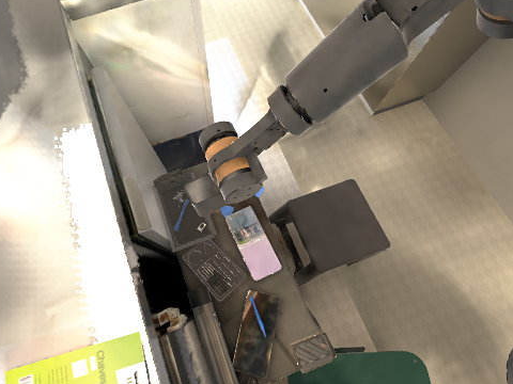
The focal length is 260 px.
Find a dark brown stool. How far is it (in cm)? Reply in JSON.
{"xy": [326, 220], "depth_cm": 92.1}
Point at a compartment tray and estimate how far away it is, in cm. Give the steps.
Position in the image: (193, 262)
Endpoints: (192, 248), (234, 289)
Size in the image = sqrt((234 - 192)^2 + (289 - 248)^2) = 59 px
True size: about 13.7 cm
Depth = focal length * true size / size in the image = 260 * 13.7 / 59 = 60.4 cm
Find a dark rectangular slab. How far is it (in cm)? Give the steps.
Position in the image: (255, 351)
Endpoints: (239, 330), (274, 337)
Size in the image = sqrt((274 - 239)^2 + (337 - 330)^2) = 36 px
True size: about 7.6 cm
Depth = focal length * true size / size in the image = 260 * 7.6 / 36 = 54.9 cm
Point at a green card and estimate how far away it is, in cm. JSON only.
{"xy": [99, 377], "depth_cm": 34.1}
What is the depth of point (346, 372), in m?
0.938
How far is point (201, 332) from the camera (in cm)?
53.5
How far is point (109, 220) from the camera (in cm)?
40.6
